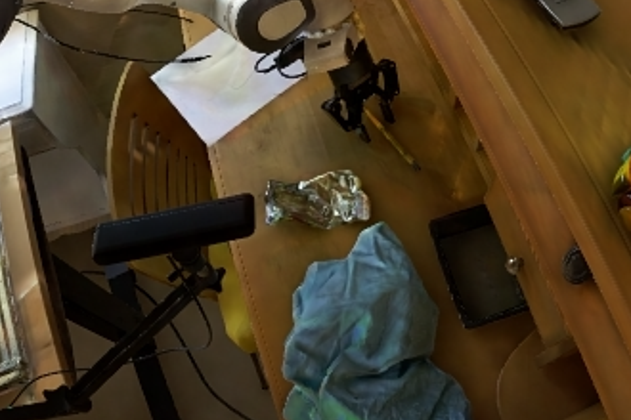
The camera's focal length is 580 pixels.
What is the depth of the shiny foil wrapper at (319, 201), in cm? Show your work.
Actual size: about 15.4 cm
Edges: (267, 208), (366, 195)
Size in pixels = sqrt((366 - 267)^2 + (208 - 195)^2) = 100 px
Distance from the camera = focal length * actual size / size in pixels = 580 * 15.4 / 100 = 89.3 cm
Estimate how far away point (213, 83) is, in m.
1.04
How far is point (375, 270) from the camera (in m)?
0.76
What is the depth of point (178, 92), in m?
1.04
